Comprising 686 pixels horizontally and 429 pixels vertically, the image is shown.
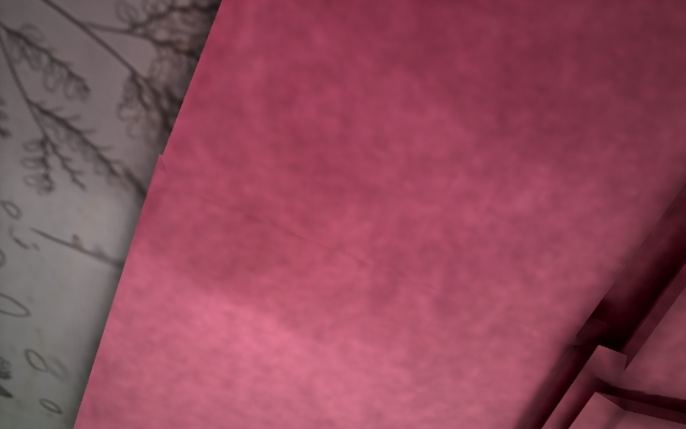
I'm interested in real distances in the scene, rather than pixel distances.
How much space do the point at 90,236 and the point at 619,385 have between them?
0.108m

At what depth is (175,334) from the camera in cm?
12.2

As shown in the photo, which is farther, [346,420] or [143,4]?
[346,420]

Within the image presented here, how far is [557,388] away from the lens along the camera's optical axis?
0.128m

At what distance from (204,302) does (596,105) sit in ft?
0.262

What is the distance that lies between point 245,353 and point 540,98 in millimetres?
74

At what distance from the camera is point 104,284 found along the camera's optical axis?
0.128m

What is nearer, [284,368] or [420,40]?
[420,40]

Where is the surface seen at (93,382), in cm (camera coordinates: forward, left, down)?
(12.8, 5.2, 3.5)

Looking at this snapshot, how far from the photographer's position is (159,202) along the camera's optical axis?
0.370ft

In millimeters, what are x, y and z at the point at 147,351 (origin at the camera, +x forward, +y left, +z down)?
(123, 39, 27)

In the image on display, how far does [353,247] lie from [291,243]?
1.2cm

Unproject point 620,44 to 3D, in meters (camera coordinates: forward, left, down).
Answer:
(0.102, -0.046, -0.028)

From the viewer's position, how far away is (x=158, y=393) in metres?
0.127

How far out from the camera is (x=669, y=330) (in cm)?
11.6

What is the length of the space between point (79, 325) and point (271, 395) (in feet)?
0.144

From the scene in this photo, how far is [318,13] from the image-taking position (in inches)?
3.92

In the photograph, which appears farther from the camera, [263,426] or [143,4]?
[263,426]

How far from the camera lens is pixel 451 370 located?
12.6 centimetres

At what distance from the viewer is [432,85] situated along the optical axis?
104 millimetres

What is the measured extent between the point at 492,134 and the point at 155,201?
62 mm
